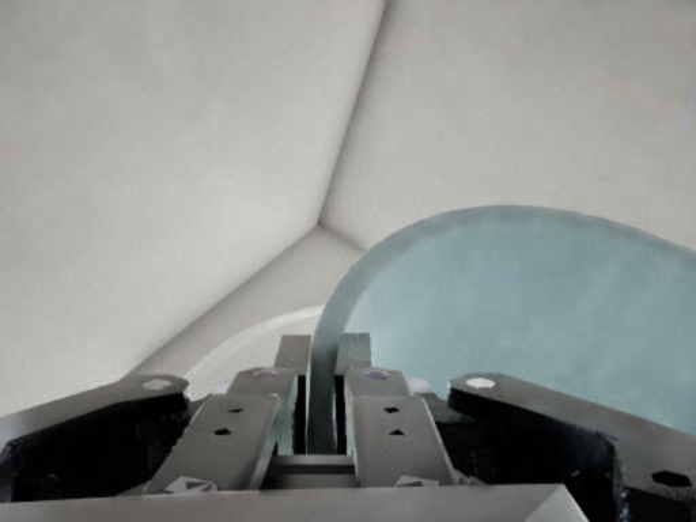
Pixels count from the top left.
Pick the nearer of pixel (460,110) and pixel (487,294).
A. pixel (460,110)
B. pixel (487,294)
B
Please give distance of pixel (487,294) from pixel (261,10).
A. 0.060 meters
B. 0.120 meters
B
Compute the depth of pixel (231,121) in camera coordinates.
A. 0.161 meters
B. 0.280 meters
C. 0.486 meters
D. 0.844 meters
B
